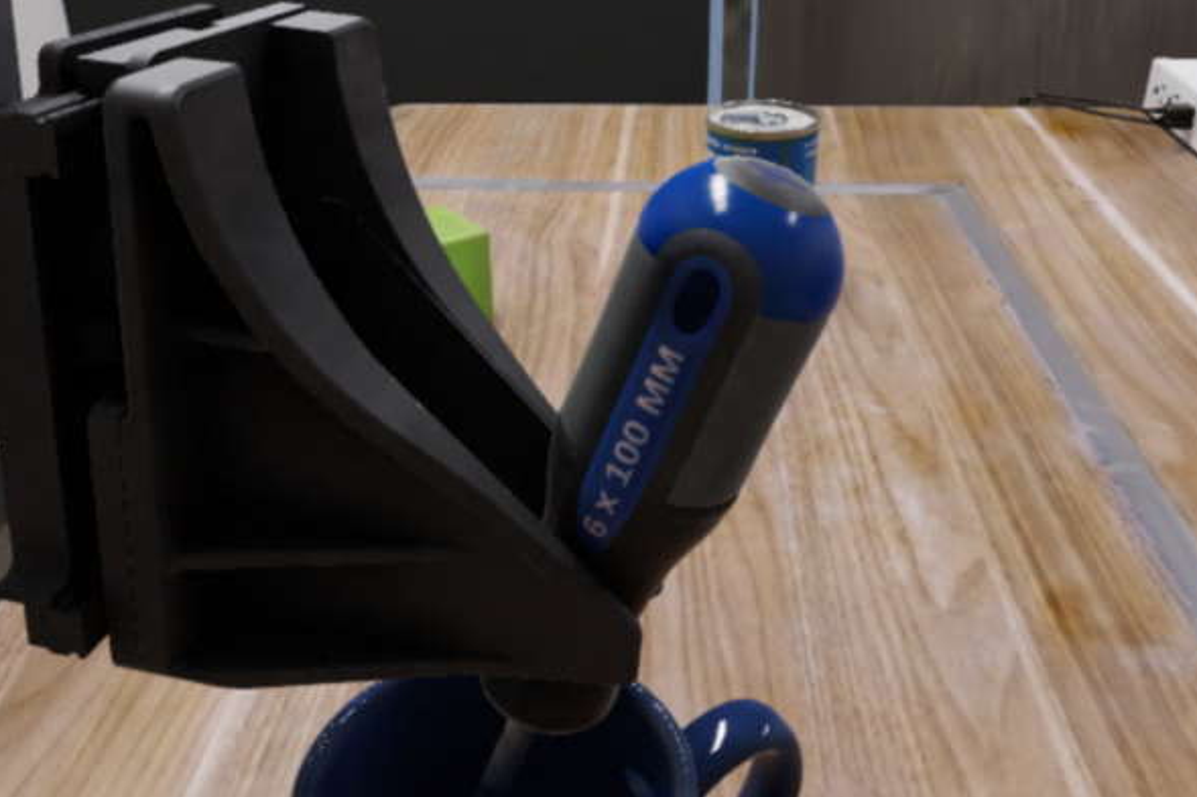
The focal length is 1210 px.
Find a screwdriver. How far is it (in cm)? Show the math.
Position in the image: (620, 474)
Opposite edges: (582, 562), (785, 169)
Apparent size = √((785 − 582)² + (562 − 169)²) = 442 px
Physical size ≈ 7.3 cm
Distance from the camera = focal length × physical size ÷ apparent size = 1210 × 7.3 ÷ 442 = 20.0 cm
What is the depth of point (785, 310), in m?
0.18
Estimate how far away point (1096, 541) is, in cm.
50.1
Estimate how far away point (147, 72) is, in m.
0.17
